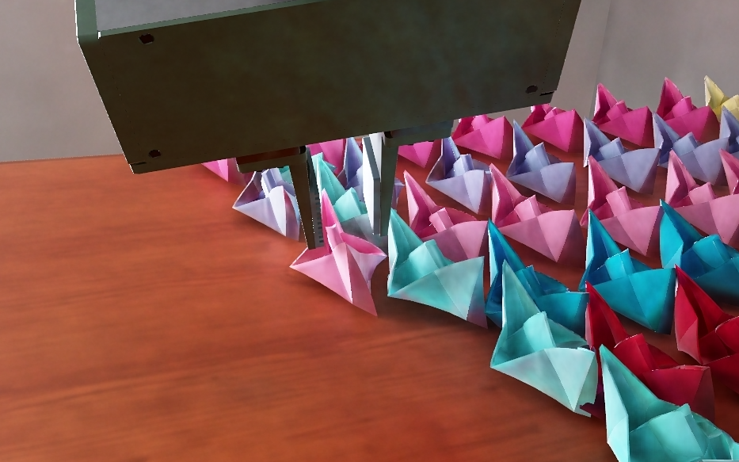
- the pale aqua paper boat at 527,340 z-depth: 37.4 centimeters
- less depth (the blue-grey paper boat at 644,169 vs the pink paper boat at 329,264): the pink paper boat
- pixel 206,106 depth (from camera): 29.7 centimeters
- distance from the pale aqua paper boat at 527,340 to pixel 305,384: 9.2 centimeters
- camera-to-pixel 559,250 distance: 47.4 centimeters
